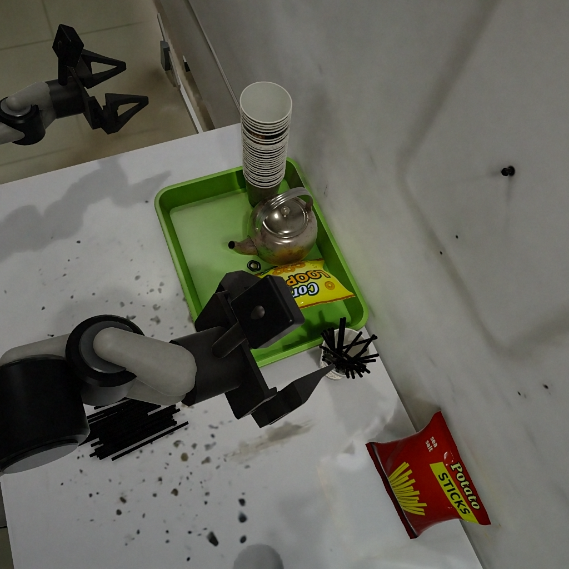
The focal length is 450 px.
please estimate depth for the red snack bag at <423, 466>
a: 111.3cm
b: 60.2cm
b
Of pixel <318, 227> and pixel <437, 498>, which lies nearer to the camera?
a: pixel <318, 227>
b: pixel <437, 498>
b
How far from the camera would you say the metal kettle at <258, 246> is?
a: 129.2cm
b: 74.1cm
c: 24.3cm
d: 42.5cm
b
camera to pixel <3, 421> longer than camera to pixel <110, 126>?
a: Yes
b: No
b
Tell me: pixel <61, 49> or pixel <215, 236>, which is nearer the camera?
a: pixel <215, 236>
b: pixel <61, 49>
b
